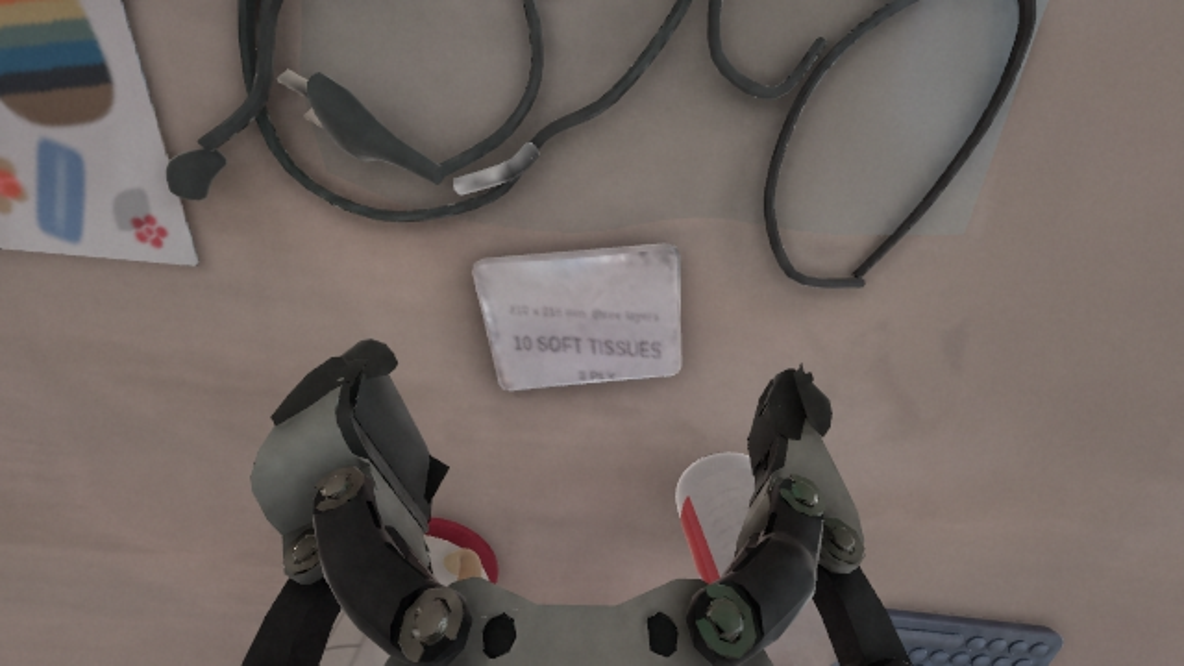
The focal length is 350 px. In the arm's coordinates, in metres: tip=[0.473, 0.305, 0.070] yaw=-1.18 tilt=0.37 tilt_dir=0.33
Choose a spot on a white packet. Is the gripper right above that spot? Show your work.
White packet: pixel (574, 339)
Going straight down, the gripper lands at: (586, 331)
Error right in the image: about -0.006 m
Error up in the image: about -0.004 m
Image right, in the arm's axes = (cos(yaw), sin(yaw)) = (cos(-1.18), sin(-1.18)) = (0.381, -0.925)
Image up, in the arm's axes = (-sin(yaw), cos(yaw)) = (0.925, 0.381)
Move = error right * image right + error up * image up = -0.006 * (0.381, -0.925) + (-0.004) * (0.925, 0.381) = (-0.006, 0.004) m
Target = tip + move = (0.473, 0.305) + (-0.006, 0.004) = (0.467, 0.309) m
Length of the move = sqrt((-0.006)^2 + 0.004^2) = 0.007 m
Lined up (within 0.02 m)? 0.007 < 0.02, so yes
